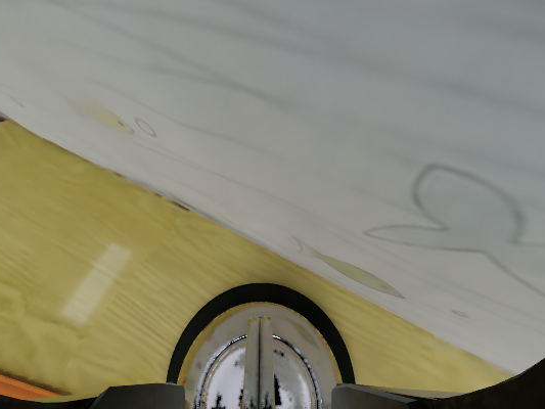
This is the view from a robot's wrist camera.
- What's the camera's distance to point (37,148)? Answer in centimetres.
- I'd say 36.1 cm.
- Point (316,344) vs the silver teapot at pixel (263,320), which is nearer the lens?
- The silver teapot at pixel (263,320), by the look of it.
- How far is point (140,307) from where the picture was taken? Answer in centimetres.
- It's 26.4 cm away.
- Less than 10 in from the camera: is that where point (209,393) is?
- yes
